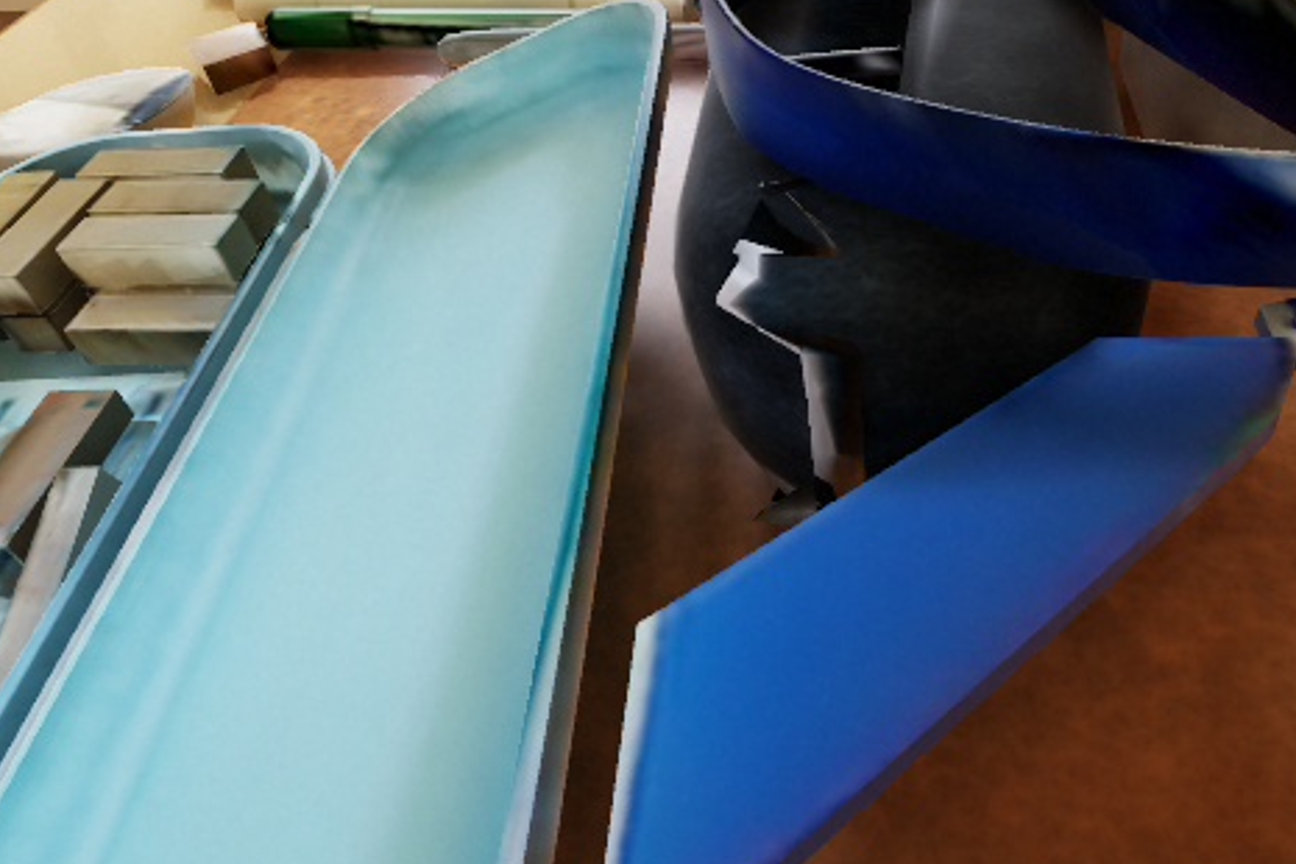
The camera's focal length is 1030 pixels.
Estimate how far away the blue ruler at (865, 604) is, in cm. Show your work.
True size: about 2.5 cm
Edges: (794, 526), (965, 715)
Apparent size = sqrt((965 - 794)^2 + (715 - 526)^2) = 255 px
Distance from the camera = focal length * true size / apparent size = 1030 * 2.5 / 255 = 10.1 cm
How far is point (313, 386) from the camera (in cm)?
17.1
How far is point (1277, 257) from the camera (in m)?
0.12
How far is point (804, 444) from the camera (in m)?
0.13
